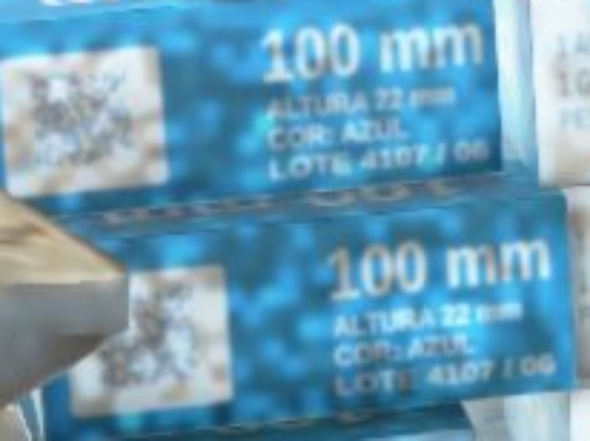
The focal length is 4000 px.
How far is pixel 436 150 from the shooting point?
918 millimetres

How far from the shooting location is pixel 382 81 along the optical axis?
913 mm

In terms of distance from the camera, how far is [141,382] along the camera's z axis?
90.0 centimetres

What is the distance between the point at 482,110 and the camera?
3.008 ft

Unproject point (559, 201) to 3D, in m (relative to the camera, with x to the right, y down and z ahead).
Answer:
(0.060, -0.004, 0.903)

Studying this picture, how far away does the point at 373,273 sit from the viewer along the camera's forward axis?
0.90 metres

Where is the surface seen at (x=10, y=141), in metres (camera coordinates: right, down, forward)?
(-0.064, -0.018, 0.905)

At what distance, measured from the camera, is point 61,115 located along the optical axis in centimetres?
90.5

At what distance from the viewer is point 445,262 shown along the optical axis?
90.3 cm

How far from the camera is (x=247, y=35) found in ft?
2.97

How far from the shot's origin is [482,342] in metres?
0.91
